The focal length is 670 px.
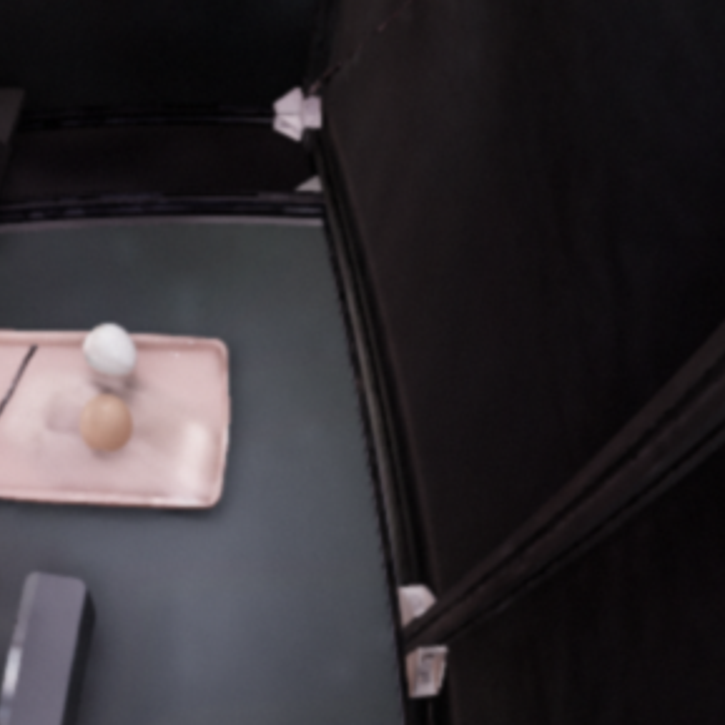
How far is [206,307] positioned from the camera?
57.4 cm

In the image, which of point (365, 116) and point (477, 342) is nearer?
point (477, 342)

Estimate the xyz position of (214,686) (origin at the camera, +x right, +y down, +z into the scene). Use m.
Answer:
(-0.091, 0.207, 0.388)

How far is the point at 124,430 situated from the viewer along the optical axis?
45.8cm

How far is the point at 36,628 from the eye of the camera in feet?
1.087

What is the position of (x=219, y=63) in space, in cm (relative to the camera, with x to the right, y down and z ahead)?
(-14.3, -34.5, 70.8)

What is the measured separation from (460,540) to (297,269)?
318 millimetres

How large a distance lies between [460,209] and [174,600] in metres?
0.316

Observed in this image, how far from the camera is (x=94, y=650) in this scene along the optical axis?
0.381m

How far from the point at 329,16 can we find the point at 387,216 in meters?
0.279

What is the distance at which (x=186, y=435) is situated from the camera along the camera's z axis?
0.491 metres

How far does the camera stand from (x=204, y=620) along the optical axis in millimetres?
413

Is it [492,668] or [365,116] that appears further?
[365,116]

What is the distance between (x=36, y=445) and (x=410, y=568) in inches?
11.44

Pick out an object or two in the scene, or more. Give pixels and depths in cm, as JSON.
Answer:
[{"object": "grey box", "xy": [46, 635], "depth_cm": 33.1}]

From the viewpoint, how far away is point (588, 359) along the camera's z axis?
0.937 ft

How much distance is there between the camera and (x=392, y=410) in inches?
21.88

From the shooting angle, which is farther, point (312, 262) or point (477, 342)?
point (312, 262)
